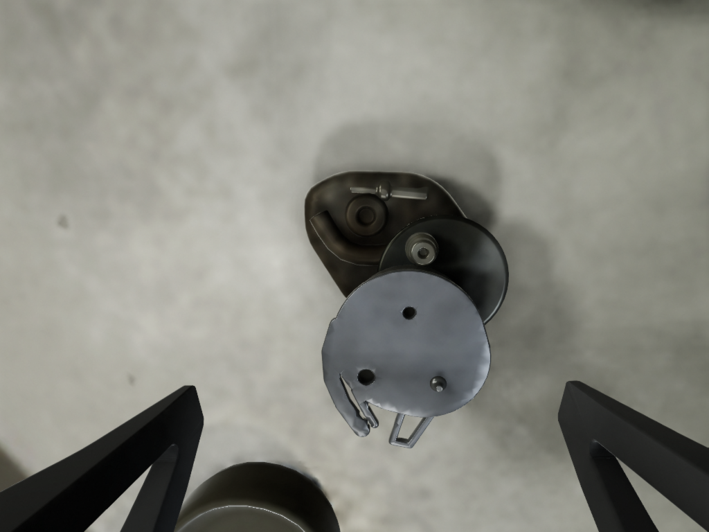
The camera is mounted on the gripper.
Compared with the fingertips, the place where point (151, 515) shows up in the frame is lower.
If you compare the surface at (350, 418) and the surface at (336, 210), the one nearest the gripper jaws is the surface at (350, 418).
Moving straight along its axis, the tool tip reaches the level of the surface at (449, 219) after 5 centimeters.
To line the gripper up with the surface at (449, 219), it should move 3 centimeters right and 4 centimeters up.
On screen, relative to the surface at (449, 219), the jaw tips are lower.
